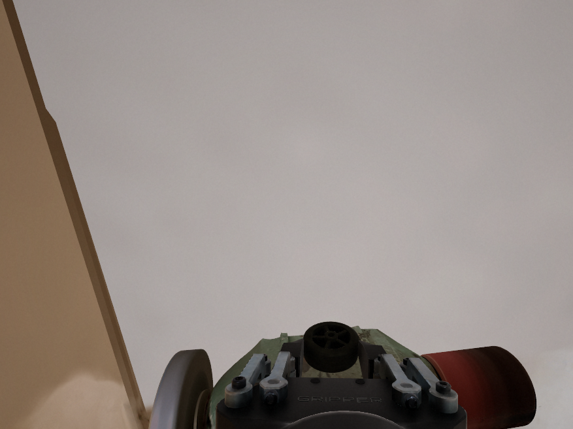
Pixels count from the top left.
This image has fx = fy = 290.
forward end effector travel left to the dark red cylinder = 6 centimetres
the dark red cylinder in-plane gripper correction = 15 centimetres to the right / 5 centimetres down
